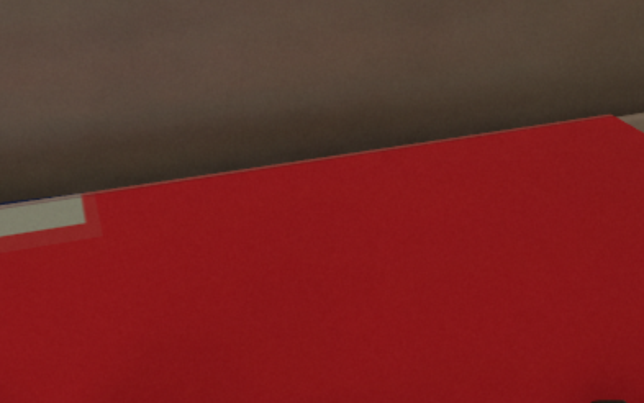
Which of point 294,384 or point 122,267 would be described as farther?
point 122,267

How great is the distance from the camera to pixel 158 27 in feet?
0.638

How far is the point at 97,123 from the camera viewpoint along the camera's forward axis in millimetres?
203

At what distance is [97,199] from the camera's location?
16.0 cm

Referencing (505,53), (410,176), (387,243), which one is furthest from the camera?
(505,53)

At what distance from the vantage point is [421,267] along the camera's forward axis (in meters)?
0.146

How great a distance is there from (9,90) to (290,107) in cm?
9.2

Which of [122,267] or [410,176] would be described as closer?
[122,267]

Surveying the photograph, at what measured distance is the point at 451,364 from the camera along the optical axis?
122mm

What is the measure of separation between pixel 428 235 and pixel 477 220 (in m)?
0.015

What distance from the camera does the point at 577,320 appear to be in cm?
13.5

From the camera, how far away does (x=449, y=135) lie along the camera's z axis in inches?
10.37

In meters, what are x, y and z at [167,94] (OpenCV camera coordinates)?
(-0.050, -0.035, 0.207)

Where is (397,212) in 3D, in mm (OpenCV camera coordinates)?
(18, 3, 164)

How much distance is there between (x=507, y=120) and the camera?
271 mm

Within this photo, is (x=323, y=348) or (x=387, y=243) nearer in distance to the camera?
(x=323, y=348)

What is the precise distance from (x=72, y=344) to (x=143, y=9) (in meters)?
0.110

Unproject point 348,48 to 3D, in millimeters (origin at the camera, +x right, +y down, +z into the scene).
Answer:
(9, -52, 225)

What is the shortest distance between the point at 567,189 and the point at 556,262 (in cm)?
3.4

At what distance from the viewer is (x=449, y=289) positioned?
14.0 cm

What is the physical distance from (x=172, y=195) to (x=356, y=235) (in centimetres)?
4.8

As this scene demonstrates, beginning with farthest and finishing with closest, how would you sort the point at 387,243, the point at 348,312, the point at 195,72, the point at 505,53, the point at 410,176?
the point at 505,53 > the point at 195,72 > the point at 410,176 > the point at 387,243 > the point at 348,312

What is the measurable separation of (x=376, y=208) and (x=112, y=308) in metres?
0.069
